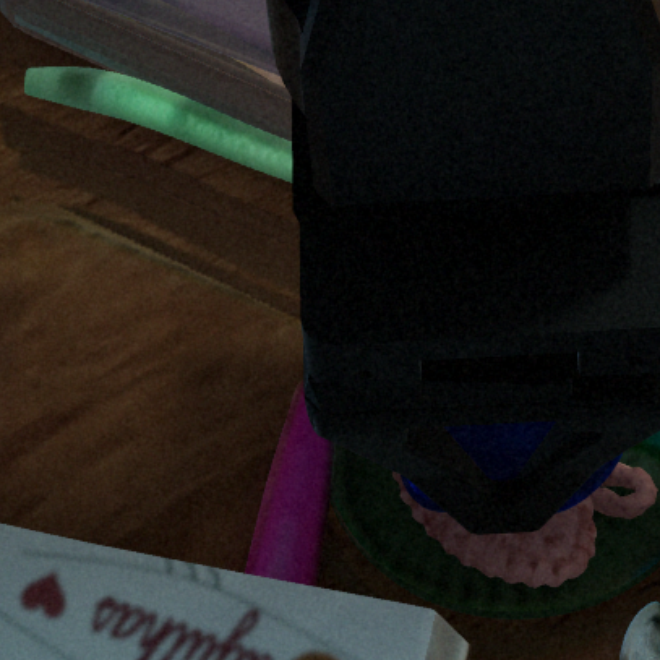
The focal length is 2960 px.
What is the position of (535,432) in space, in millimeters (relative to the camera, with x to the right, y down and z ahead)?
(41, 20, 587)

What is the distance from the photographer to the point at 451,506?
0.567m

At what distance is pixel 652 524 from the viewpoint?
0.602 meters

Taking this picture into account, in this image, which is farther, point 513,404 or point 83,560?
point 83,560

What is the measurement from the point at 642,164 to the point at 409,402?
0.216 feet

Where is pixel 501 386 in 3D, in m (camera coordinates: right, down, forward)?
(0.029, 0.010, 0.505)

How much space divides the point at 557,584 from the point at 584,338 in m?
0.117

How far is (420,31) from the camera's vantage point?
0.443 metres

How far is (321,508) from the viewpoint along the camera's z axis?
1.970 feet

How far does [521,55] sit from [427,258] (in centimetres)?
5.7

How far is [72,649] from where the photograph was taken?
21.80 inches

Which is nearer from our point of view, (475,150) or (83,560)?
(475,150)

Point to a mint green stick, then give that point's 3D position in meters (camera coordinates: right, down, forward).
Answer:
(132, 91), at (-0.043, -0.052, 0.651)

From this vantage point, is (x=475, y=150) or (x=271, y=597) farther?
(x=271, y=597)

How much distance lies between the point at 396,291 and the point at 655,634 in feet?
0.427

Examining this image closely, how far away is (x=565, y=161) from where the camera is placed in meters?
0.469

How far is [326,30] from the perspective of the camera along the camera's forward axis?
445 millimetres

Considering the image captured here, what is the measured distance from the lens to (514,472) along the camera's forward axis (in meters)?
0.582
